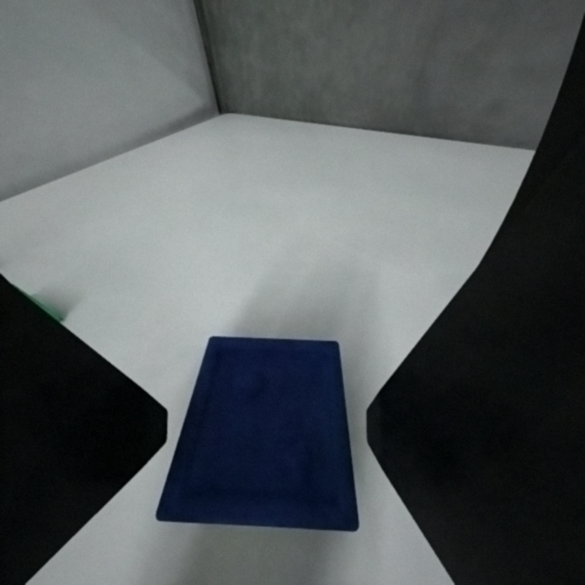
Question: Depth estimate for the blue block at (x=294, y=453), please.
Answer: The camera is 6.6 cm from the blue block at (x=294, y=453).

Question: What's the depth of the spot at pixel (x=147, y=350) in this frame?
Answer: It's about 20.1 cm away.

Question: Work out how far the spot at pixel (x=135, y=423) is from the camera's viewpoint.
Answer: That's 6.6 cm.

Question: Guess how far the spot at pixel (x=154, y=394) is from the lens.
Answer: The depth is 17.7 cm.

